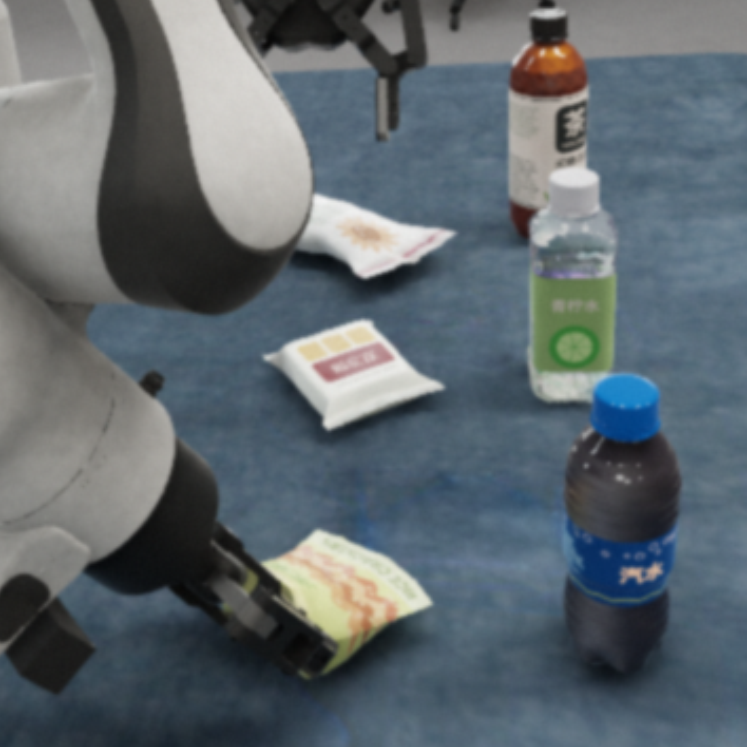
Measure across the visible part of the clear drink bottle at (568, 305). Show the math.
Physical size ≈ 5.7 cm
Endpoints: (529, 305), (616, 305)
Size in the image = 616 - 529 = 87 px
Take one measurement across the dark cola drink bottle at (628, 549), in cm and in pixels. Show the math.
Physical size ≈ 5.3 cm
Endpoints: (563, 545), (675, 553)
Size in the image = sqrt((675 - 563)^2 + (553 - 545)^2) = 112 px
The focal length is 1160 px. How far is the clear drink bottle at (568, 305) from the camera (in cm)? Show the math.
Distance from the camera = focal length * physical size / size in the image = 1160 * 5.7 / 87 = 76.0 cm
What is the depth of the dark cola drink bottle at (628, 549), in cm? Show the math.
Distance from the camera = focal length * physical size / size in the image = 1160 * 5.3 / 112 = 54.9 cm
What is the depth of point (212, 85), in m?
0.42
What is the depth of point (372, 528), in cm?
72.7
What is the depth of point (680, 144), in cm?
121.7
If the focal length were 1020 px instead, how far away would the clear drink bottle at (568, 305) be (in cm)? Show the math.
Distance from the camera = focal length * physical size / size in the image = 1020 * 5.7 / 87 = 66.8 cm
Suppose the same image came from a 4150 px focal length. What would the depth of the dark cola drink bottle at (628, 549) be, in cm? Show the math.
Distance from the camera = focal length * physical size / size in the image = 4150 * 5.3 / 112 = 196.4 cm
